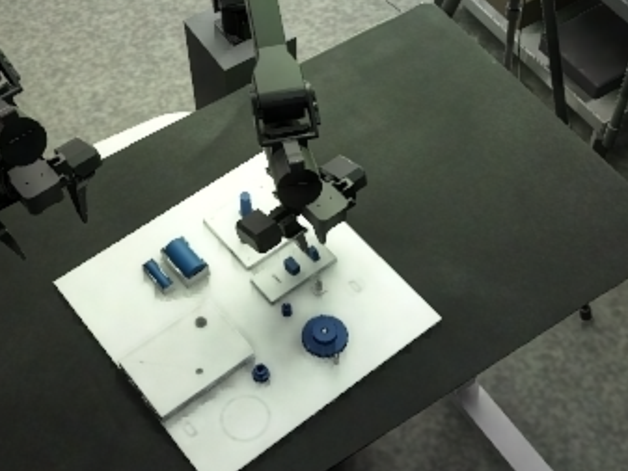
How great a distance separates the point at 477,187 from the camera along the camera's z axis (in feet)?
5.256

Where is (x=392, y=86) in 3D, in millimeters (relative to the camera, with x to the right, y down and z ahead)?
(125, -239, 1716)

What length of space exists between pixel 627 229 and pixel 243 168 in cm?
56.5

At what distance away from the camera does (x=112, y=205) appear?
5.202ft

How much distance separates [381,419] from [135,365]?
0.327 metres

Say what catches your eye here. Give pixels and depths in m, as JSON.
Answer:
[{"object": "white board", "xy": [245, 289], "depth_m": 1.496}]

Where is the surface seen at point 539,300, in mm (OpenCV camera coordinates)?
(308, 88, 1492)

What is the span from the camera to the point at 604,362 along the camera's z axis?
7.855 ft

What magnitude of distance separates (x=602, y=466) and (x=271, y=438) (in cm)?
111.9

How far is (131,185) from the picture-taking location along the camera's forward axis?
160.7 centimetres

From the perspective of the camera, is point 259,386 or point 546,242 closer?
point 259,386

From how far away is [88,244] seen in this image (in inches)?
60.89

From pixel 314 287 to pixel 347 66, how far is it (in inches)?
16.95

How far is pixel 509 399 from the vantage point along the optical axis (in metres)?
2.345

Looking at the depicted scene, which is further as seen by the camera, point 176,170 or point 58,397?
point 176,170

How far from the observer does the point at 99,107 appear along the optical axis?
110.99 inches

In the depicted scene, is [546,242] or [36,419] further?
[546,242]

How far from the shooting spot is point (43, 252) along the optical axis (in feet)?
5.051
